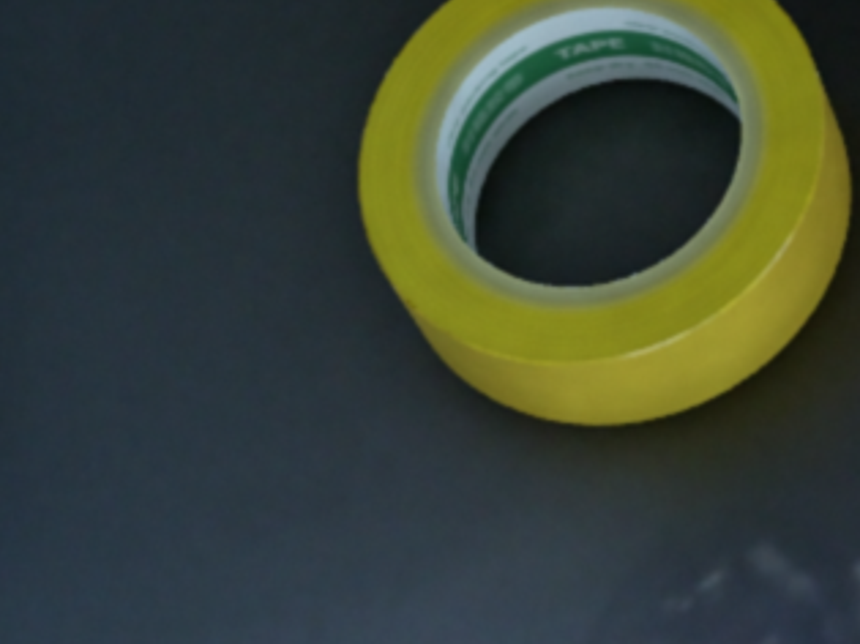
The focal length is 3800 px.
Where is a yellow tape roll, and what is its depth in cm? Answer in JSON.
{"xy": [514, 9], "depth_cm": 95.3}
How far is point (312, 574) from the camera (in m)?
0.94
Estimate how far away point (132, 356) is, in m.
0.98
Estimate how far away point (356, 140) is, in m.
0.99
